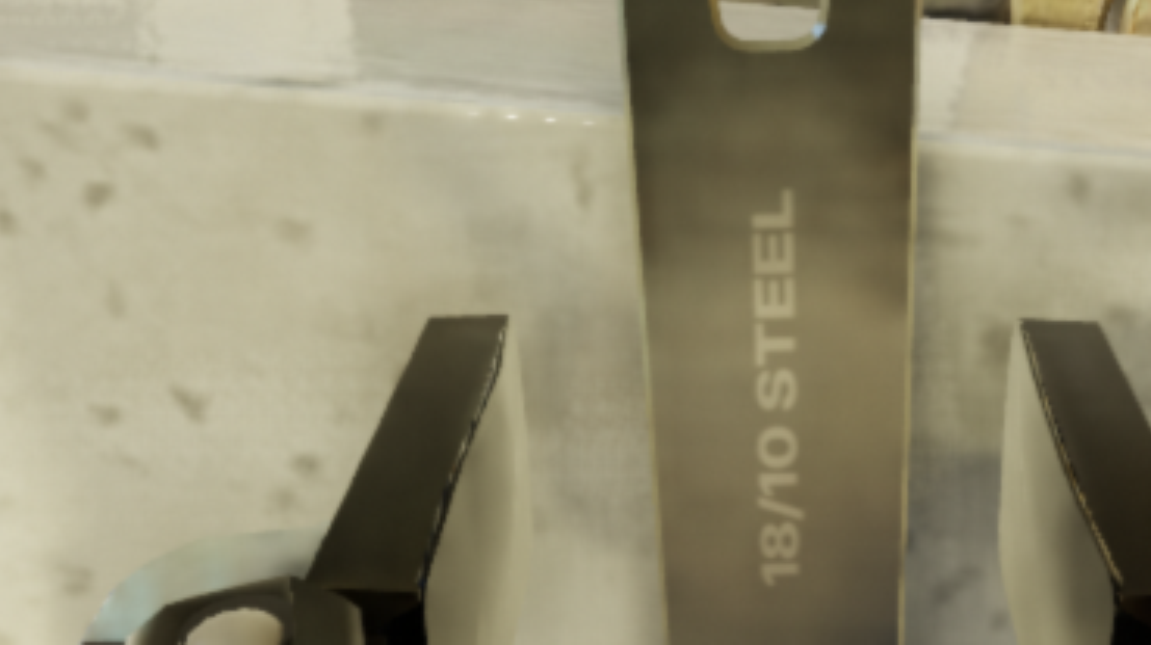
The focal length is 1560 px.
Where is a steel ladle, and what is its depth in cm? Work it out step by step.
Location: (759, 447)
Endpoints: (630, 196), (917, 196)
Apparent size = 917 - 630 = 287 px
True size ≈ 2.2 cm
Distance = focal length * true size / apparent size = 1560 * 2.2 / 287 = 12.0 cm
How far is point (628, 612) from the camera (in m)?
0.14
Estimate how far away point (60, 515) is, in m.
0.13
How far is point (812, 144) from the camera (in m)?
0.12
